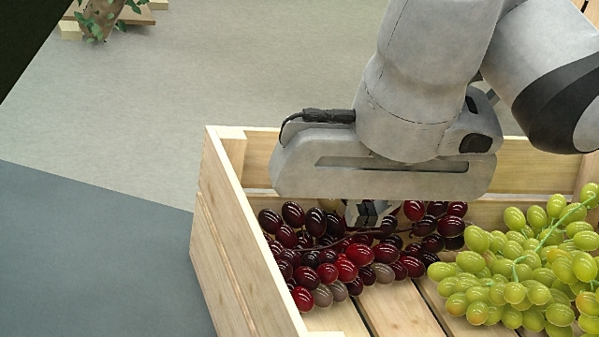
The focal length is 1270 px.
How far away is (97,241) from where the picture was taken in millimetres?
1220

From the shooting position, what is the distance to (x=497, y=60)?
3.372 ft

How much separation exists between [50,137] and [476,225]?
1.428 metres

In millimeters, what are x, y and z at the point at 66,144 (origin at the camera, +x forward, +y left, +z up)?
(2496, 458, 47)

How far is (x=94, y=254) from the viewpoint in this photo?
3.928 feet

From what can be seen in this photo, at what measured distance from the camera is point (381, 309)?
1170mm

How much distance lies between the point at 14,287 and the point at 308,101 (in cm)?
180.6

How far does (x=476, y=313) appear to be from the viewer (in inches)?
45.20

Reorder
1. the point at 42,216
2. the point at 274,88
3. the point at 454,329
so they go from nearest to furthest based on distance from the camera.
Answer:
the point at 454,329 < the point at 42,216 < the point at 274,88

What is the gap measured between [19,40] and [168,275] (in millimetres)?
1102

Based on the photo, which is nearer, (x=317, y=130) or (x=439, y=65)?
(x=439, y=65)

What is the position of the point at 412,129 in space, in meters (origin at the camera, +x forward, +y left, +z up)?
(1.041, -0.093, 0.032)

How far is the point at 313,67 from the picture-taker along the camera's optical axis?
10.143 feet

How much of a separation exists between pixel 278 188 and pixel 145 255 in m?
0.181

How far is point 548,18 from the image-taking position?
1013mm

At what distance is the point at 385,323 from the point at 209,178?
206mm

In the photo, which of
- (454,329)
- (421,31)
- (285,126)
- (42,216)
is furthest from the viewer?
(42,216)

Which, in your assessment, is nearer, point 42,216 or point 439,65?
point 439,65

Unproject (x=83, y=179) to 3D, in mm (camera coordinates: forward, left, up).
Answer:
(2373, 403, -20)

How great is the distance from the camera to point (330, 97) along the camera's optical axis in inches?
115.44

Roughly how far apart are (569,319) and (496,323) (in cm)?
7.3

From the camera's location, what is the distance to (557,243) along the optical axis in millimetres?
1257

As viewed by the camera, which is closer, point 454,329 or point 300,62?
point 454,329
